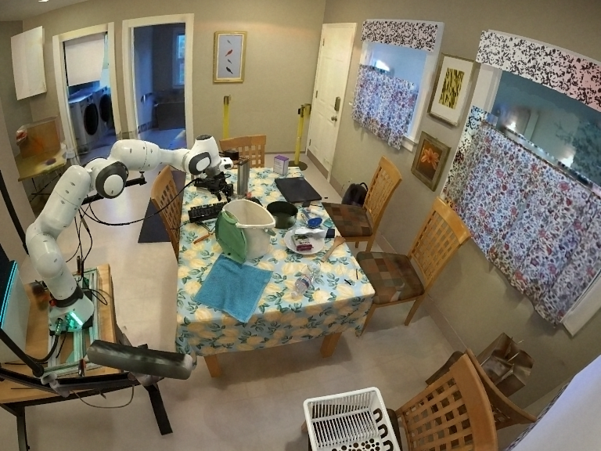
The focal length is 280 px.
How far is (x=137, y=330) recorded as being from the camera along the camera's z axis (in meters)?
1.688

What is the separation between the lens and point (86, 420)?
106.8cm

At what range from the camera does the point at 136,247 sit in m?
2.350

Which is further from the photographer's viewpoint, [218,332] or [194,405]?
[194,405]

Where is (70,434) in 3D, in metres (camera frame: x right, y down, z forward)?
(-1.396, 1.268, 0.949)

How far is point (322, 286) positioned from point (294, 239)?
1.020ft

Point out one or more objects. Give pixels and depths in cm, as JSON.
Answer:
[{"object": "chair", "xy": [402, 287], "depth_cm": 173.6}, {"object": "blue towel", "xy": [242, 289], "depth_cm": 122.6}, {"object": "cream bin", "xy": [245, 221], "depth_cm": 151.2}, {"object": "white dish rack", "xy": [375, 395], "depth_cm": 106.4}]

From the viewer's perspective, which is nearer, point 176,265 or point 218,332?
point 218,332

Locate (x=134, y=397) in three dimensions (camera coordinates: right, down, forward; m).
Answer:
(-1.021, 1.060, 1.302)

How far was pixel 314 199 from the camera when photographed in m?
1.860

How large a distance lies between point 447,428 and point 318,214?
1368mm

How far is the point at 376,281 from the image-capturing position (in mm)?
1760

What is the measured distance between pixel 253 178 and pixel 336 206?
76.2cm

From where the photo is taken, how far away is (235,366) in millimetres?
1622

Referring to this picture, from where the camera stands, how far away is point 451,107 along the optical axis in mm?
1671

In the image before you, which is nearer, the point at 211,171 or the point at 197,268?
the point at 211,171

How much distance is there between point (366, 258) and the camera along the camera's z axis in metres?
1.922

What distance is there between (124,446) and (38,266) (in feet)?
4.137
